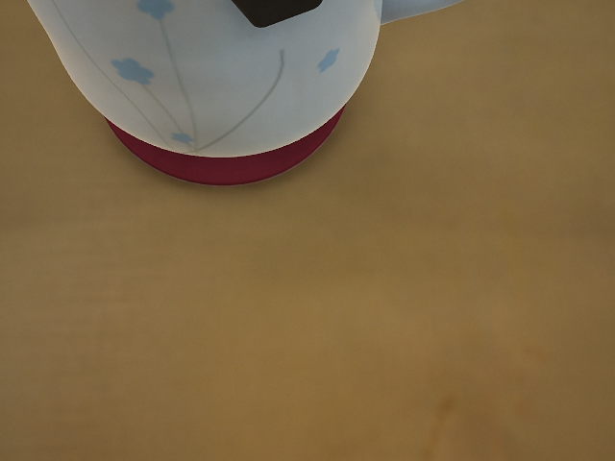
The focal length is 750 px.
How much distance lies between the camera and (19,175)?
0.807 ft

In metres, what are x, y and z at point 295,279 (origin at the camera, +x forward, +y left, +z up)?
(0.242, 0.004, -0.016)

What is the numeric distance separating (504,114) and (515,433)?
10.9 cm

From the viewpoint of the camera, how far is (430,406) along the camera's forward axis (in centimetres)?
23.3

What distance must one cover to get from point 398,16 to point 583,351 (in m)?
0.122

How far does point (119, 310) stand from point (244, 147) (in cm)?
7.4

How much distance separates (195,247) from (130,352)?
0.128ft

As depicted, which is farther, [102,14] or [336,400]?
[336,400]

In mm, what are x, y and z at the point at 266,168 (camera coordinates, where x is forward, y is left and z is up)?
(248, 14, 21)

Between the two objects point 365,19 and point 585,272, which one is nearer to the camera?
point 365,19

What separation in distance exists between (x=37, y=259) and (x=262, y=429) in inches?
3.53

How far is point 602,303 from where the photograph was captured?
0.246 meters

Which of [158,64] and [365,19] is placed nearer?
[158,64]

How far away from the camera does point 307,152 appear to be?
25.0cm

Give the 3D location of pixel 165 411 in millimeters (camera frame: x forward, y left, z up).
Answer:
(228, 43, -55)

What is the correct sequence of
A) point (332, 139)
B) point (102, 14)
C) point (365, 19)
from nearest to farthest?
point (102, 14) < point (365, 19) < point (332, 139)

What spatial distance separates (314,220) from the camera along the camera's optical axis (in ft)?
0.813

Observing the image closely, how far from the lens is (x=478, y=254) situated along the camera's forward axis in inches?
9.77

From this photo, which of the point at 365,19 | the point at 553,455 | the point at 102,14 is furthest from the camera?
the point at 553,455

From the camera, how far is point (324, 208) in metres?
0.249

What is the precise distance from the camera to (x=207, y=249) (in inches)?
9.56

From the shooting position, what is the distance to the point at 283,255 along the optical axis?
9.60 inches

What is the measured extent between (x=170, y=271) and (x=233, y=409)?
0.159ft
